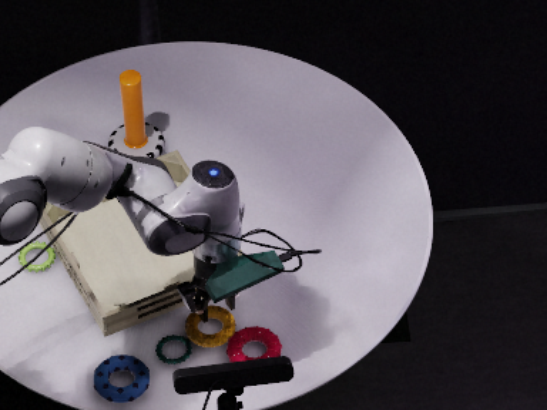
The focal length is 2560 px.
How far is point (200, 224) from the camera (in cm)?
416.0
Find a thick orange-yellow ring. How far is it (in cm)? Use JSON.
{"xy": [218, 336], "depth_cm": 440.9}
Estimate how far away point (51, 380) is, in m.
4.39
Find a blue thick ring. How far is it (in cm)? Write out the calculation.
Location: (114, 396)
Edge pixels: (92, 378), (149, 378)
Size in pixels = 149 - 92 = 57 px
Actual size ≈ 9.7 cm
Depth = focal length · actual size / size in pixels = 2560 · 9.7 / 57 = 435.6 cm
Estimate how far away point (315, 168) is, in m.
4.68
